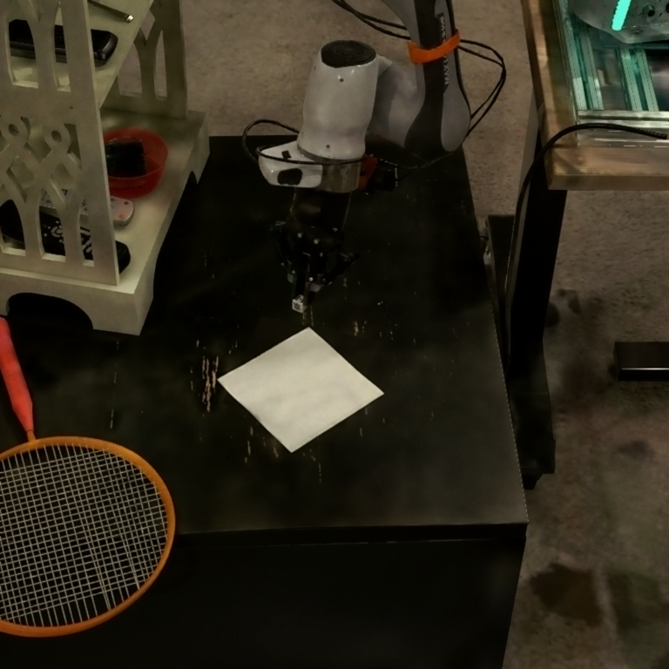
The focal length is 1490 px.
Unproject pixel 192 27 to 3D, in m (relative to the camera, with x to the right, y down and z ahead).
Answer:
(-0.316, -0.682, 3.312)

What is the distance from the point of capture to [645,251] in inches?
112.18

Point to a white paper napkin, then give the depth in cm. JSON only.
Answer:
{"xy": [293, 371], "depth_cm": 209.6}

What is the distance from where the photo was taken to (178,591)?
6.575 feet

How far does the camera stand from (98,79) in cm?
190.0

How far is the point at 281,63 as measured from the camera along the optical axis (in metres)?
3.228

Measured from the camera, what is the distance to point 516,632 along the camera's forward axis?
2.259 m

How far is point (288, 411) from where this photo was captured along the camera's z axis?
6.708 ft

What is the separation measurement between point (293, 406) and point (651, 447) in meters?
0.762

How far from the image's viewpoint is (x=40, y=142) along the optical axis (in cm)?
229.8

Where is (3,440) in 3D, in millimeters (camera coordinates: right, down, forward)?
(-445, 142, 2002)

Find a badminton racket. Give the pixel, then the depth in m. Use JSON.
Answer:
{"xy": [10, 358], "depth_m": 2.065}

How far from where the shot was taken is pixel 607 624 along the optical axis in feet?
7.475

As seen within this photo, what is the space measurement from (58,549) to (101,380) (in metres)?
0.268

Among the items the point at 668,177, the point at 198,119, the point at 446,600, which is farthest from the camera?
the point at 198,119

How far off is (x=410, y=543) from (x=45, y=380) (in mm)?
558

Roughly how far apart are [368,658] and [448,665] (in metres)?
0.120

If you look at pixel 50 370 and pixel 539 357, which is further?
pixel 539 357

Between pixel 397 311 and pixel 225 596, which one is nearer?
pixel 225 596
